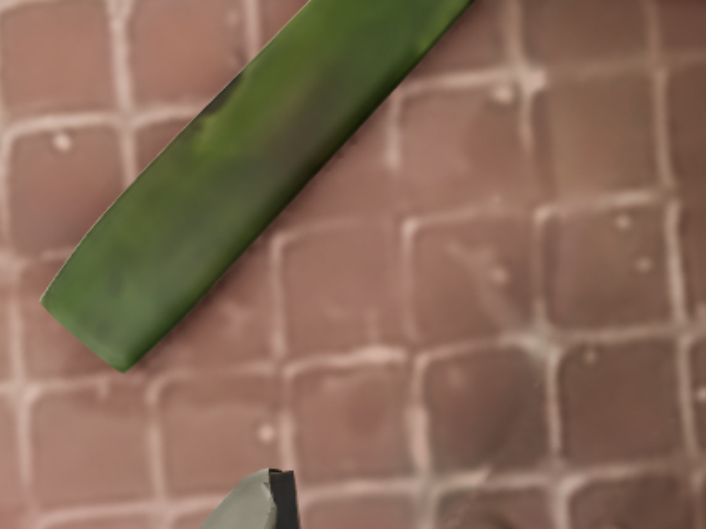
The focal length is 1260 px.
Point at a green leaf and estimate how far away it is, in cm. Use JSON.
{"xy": [247, 167], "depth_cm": 21.4}
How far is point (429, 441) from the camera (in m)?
0.22
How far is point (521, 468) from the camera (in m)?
0.22
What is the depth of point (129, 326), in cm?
21.5
